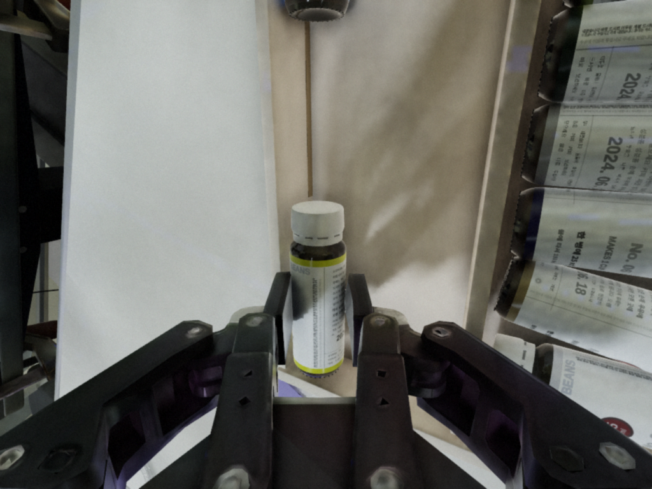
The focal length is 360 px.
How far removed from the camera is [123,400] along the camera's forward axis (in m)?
0.086

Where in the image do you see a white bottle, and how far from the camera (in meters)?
(319, 314), 0.150 meters

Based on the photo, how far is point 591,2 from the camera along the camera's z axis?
0.094 metres

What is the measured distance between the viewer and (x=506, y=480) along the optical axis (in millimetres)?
90

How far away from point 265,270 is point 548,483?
0.540 ft

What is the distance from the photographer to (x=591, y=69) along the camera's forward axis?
0.301ft

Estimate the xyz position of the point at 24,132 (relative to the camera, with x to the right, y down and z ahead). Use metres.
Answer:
(-0.319, -0.118, 0.379)

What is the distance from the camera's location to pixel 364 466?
63mm

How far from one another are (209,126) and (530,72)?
0.154 m

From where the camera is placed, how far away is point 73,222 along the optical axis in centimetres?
30.8

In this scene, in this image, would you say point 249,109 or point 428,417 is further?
point 249,109

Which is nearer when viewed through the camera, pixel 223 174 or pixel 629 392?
pixel 629 392

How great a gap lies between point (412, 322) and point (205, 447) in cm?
11.2

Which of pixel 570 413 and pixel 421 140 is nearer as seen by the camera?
pixel 570 413

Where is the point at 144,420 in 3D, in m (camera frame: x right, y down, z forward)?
(-0.047, 0.046, 0.093)

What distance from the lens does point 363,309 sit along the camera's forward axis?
0.416 feet

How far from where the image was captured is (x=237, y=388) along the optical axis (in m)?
0.081

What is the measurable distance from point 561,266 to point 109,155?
10.86 inches
